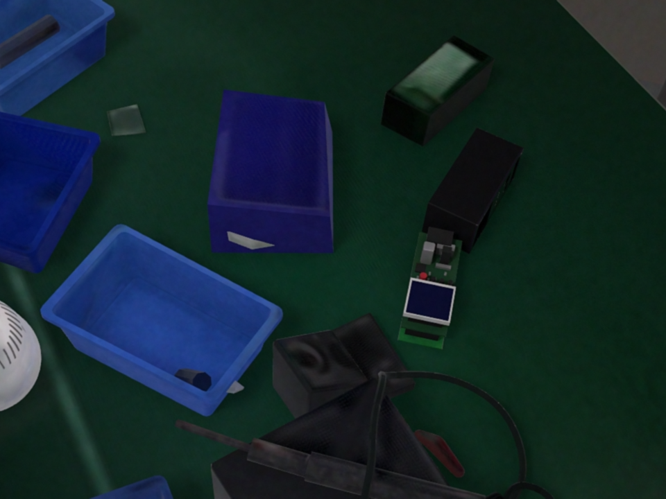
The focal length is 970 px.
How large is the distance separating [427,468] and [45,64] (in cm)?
47.9

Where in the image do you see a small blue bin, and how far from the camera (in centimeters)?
(32,193), 79.6 centimeters

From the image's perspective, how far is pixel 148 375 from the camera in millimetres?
679

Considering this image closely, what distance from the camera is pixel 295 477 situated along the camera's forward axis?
0.583 meters

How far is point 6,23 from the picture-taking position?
34.77 inches

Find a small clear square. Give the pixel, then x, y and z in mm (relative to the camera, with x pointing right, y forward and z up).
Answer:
[116,118], at (-189, 849, 114)

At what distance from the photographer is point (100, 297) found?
2.377ft

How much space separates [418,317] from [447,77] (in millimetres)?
248

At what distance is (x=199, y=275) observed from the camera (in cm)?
70.8

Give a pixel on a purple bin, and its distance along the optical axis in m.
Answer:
(272, 215), 0.732 m

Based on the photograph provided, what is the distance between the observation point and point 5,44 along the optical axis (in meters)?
0.868

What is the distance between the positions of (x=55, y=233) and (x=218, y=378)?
0.177 meters

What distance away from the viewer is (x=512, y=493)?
0.645 metres

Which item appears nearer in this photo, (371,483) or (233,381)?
(371,483)

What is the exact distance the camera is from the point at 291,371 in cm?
64.6

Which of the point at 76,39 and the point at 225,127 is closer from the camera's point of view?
the point at 225,127

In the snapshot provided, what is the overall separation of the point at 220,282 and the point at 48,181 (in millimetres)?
203

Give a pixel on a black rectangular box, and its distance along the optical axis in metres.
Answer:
[462, 197], 0.770 metres

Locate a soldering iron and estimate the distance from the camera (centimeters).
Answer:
[263, 453], 57.5 centimeters

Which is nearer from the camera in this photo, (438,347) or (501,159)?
(438,347)

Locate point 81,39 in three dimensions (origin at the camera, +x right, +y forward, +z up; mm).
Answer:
(-220, 851, 184)

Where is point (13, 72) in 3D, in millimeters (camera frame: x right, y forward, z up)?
(-287, 874, 159)
